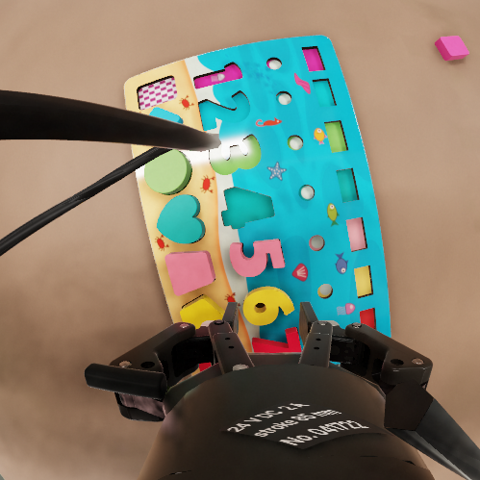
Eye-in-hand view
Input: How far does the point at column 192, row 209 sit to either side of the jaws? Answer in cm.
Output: Measured left/right from the fingertips, the point at column 192, row 209 sits 5.4 cm to the left.
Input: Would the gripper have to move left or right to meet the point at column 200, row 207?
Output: Relative to the end effector, the point at column 200, row 207 falls on the left.
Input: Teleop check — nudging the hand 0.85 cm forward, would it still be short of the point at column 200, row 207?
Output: Yes.
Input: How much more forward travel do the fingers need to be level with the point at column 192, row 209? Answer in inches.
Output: Projected onto the approach axis, the distance from the fingertips to the point at column 192, row 209 comes to 0.3 in.
